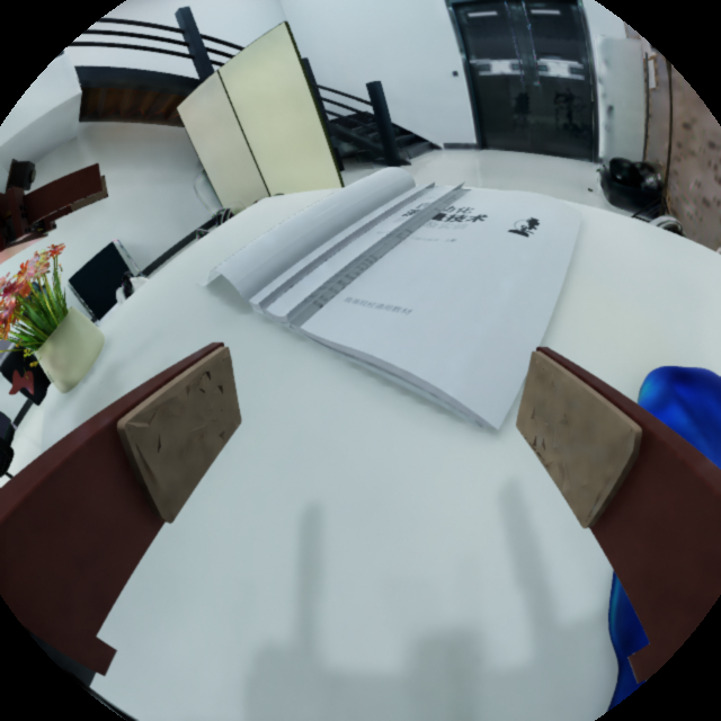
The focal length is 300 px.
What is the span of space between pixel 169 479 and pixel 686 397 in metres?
0.170

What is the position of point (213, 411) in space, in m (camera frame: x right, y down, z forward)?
(-0.034, 0.012, 0.061)

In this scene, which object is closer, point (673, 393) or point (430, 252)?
point (673, 393)

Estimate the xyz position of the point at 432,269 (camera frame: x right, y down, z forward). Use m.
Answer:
(0.046, -0.058, 0.181)

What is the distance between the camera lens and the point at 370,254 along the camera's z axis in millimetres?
227

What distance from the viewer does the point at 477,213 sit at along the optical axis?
231 millimetres

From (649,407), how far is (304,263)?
0.824 feet

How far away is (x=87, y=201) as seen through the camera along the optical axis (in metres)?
0.164

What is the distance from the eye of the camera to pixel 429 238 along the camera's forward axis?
22.0 cm

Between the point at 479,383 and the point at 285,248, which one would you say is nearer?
the point at 479,383

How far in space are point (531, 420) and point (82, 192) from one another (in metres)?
0.289

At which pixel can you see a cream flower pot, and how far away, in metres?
(55, 343), 0.231 metres

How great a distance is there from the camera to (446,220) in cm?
23.8

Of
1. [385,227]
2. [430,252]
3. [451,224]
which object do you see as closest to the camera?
[430,252]

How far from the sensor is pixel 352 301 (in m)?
0.187

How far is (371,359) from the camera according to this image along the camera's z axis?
5.77 inches

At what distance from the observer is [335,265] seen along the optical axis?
0.741 feet

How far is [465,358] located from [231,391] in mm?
100
